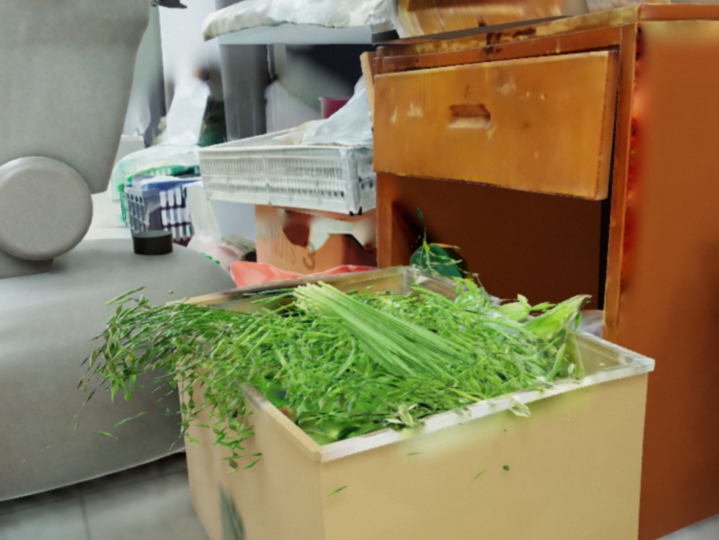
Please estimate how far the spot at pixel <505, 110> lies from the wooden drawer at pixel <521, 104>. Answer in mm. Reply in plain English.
Roughly 26 millimeters.
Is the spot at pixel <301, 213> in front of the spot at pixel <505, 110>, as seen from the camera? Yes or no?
No
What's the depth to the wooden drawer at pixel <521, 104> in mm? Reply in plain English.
Approximately 765 millimeters.
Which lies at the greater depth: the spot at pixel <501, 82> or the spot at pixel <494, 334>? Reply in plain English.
The spot at pixel <501, 82> is further away.
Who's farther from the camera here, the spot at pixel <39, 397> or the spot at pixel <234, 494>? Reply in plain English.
The spot at pixel <39, 397>, it's more distant.
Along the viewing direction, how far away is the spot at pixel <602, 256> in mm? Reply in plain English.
I'd say 1301 millimeters.
